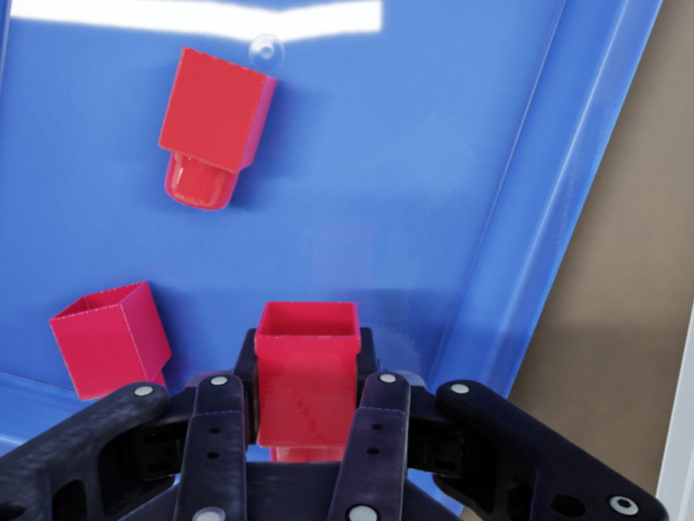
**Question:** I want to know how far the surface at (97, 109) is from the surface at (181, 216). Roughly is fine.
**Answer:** 0.06 m

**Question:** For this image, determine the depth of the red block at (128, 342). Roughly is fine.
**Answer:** 0.23 m

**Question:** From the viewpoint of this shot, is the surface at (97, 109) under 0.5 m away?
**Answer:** yep

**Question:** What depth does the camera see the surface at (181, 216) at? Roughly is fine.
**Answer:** 0.25 m

